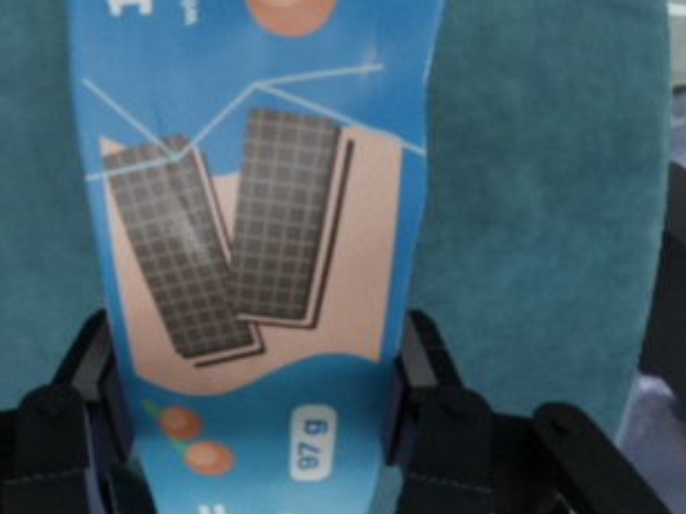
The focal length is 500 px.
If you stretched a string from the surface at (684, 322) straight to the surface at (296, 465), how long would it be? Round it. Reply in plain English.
Around 42 cm, point to point.
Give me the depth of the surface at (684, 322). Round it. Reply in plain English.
The camera is 38 cm from the surface at (684, 322).
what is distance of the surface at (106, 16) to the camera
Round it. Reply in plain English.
Close to 6 cm.
